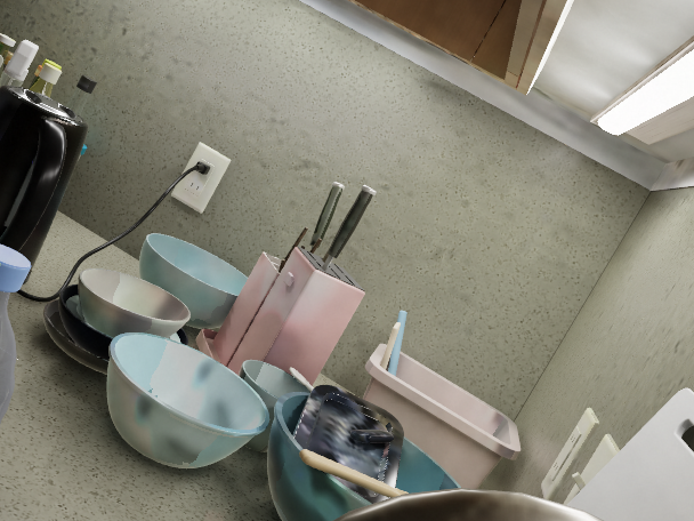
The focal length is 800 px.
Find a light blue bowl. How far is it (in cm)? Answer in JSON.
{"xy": [162, 406], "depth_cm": 80.8}
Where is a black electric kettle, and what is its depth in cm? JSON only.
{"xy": [21, 195], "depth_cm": 105.1}
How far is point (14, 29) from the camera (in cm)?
158.1
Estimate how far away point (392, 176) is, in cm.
145.8
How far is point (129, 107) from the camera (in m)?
1.54
